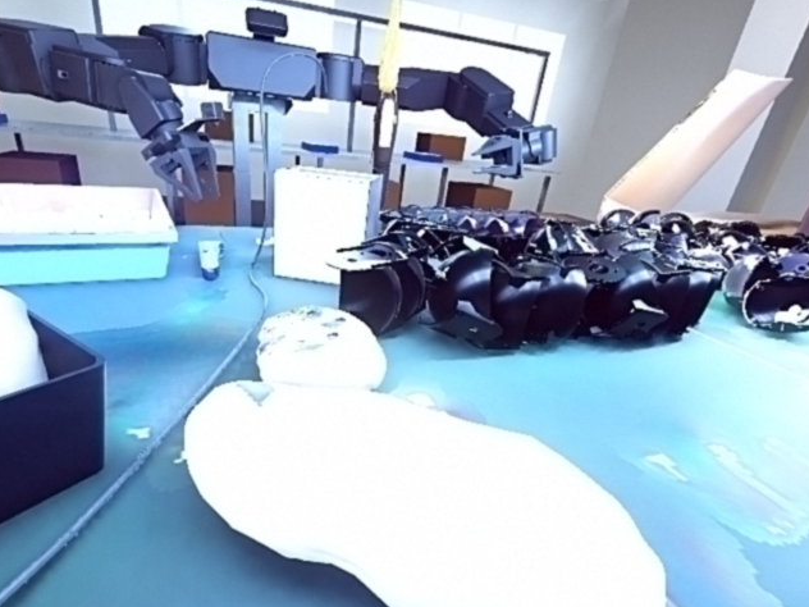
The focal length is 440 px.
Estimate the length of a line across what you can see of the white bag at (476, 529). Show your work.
Physical size: about 22.9 cm
Edges: (184, 444), (665, 584)
Apparent size = sqrt((665 - 184)^2 + (584 - 444)^2) = 501 px
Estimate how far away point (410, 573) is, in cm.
18.1
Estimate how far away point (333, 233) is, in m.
0.58
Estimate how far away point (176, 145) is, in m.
0.69
